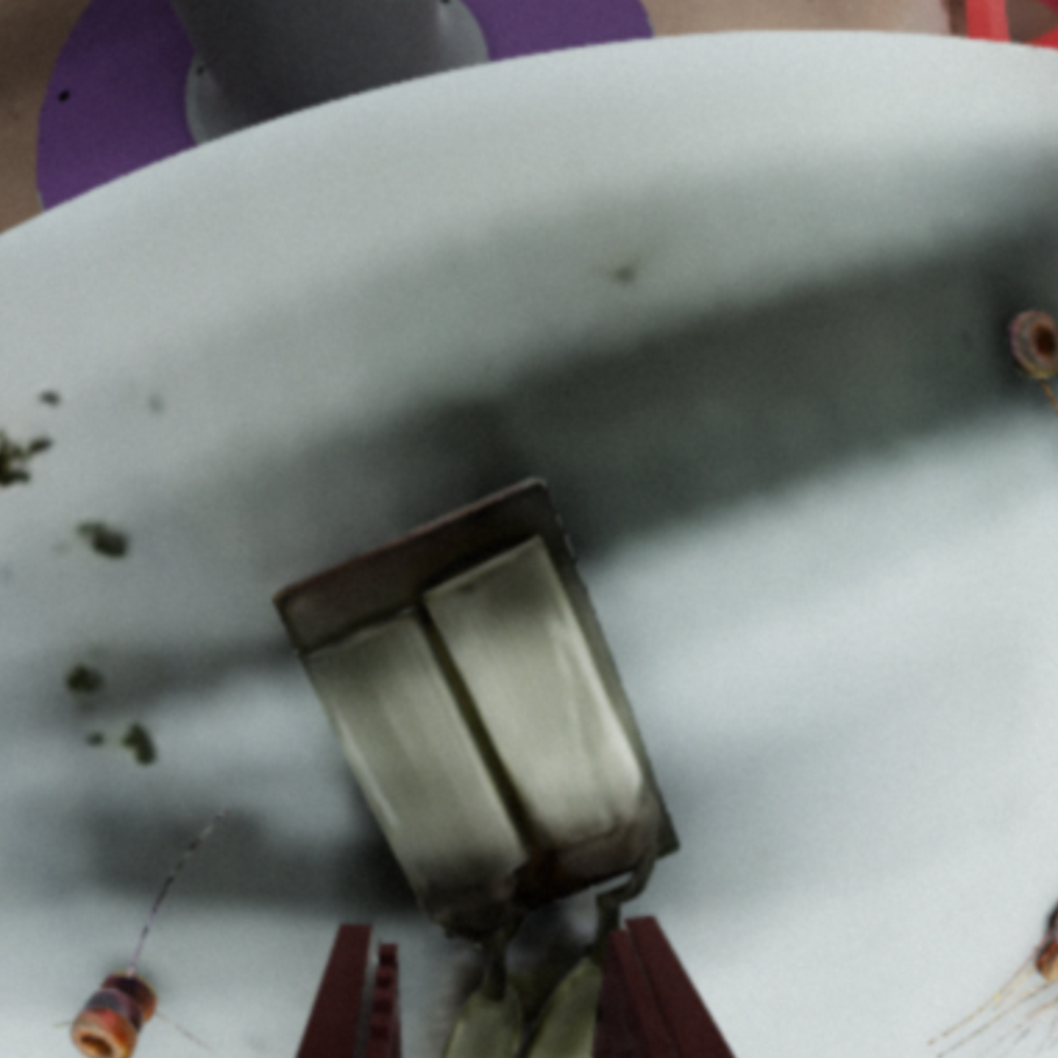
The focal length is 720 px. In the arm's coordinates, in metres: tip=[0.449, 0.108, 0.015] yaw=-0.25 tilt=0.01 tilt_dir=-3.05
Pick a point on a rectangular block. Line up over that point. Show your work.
Rectangular block: pixel (452, 728)
Where the gripper would land: (486, 882)
Offset right in the picture ≈ -0.005 m
Offset up in the picture ≈ 0.025 m
Picture right, in the arm's axes = (cos(yaw), sin(yaw)) = (cos(-0.25), sin(-0.25)) = (0.969, -0.247)
Picture up, in the arm's axes = (-sin(yaw), cos(yaw)) = (0.247, 0.969)
Move = offset right × picture right + offset up × picture up = -0.005 × (0.969, -0.247) + 0.025 × (0.247, 0.969) = (0.001, 0.025) m
Target = tip + move = (0.449, 0.108) + (0.001, 0.025) = (0.450, 0.133) m
Distance to move = √(0.001² + 0.025²) = 0.025 m
Lined up before moving (within 0.02 m)? 0.025 ≥ 0.02, so no
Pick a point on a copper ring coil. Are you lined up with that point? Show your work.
Copper ring coil: pixel (1025, 341)
Where the gripper would land: (486, 882)
Offset right in the picture ≈ 0.102 m
Offset up in the picture ≈ 0.089 m
Picture right, in the arm's axes = (cos(yaw), sin(yaw)) = (cos(-0.25), sin(-0.25)) = (0.969, -0.247)
Picture up, in the arm's axes = (-sin(yaw), cos(yaw)) = (0.247, 0.969)
Move = offset right × picture right + offset up × picture up = 0.102 × (0.969, -0.247) + 0.089 × (0.247, 0.969) = (0.121, 0.061) m
Target = tip + move = (0.449, 0.108) + (0.121, 0.061) = (0.570, 0.169) m
Distance to move = √(0.121² + 0.061²) = 0.136 m
Lined up (within 0.02 m)? 0.136 ≥ 0.02, so no
